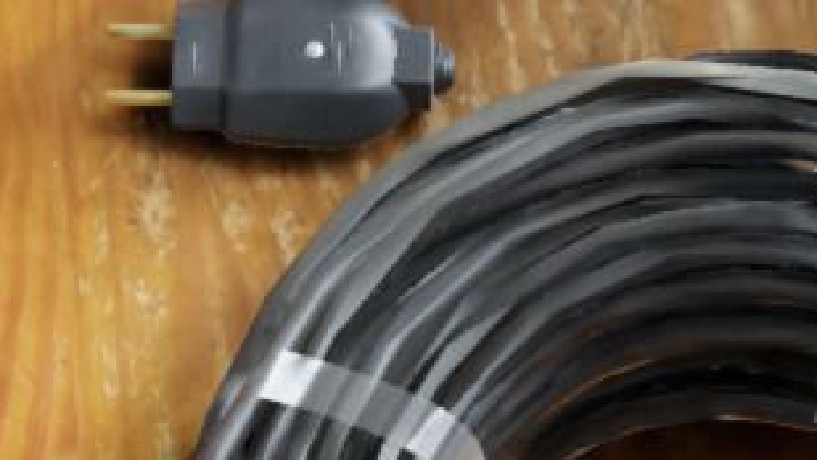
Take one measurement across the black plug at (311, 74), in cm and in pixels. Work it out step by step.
Actual size ≈ 7.4 cm
Edges: (172, 74), (454, 74)
Size in the image = 454 - 172 = 282 px
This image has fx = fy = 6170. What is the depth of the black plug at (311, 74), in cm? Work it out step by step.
Depth = focal length * actual size / size in the image = 6170 * 7.4 / 282 = 161.9 cm
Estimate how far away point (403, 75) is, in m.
1.608
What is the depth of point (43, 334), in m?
1.615
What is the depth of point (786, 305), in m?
1.523
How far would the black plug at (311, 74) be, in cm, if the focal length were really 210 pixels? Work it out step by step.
Depth = focal length * actual size / size in the image = 210 * 7.4 / 282 = 5.5 cm
